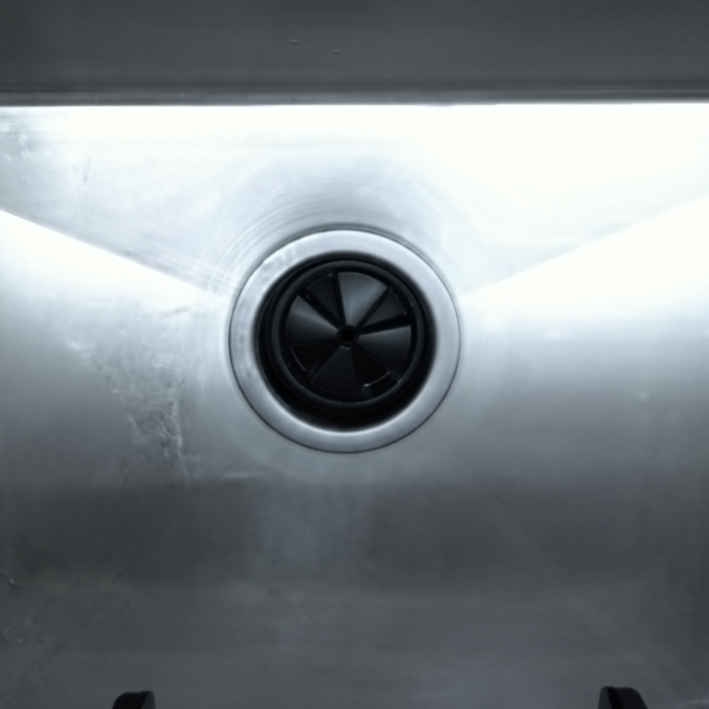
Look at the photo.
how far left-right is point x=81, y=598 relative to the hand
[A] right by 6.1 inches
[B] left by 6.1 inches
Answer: B
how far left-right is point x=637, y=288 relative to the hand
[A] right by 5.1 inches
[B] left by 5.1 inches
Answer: A
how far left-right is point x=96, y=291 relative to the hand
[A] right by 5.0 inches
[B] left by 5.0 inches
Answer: B
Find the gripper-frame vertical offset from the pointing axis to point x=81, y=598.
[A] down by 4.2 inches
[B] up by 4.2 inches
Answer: A
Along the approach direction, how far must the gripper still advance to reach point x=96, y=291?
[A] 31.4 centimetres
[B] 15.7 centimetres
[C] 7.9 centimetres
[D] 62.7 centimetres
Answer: B
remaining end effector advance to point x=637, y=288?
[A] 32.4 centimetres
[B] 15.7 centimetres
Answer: B
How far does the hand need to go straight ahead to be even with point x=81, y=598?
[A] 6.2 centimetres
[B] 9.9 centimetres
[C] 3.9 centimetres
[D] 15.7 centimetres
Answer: D
